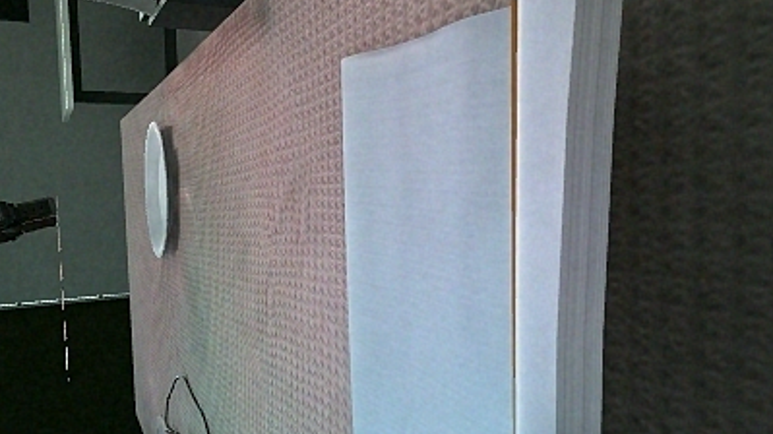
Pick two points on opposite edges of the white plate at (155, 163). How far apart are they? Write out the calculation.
True span ≈ 16.3 cm
Edges: (159, 130), (159, 257)
Apparent span = 257 − 130 = 127 px
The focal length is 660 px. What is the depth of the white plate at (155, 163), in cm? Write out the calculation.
Distance = focal length × true span ÷ apparent span = 660 × 16.3 ÷ 127 = 84.7 cm
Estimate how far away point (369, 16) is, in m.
0.328
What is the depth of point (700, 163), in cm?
16.9
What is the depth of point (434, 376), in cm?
28.4
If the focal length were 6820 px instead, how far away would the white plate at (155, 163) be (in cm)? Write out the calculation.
Distance = focal length × true span ÷ apparent span = 6820 × 16.3 ÷ 127 = 875.3 cm
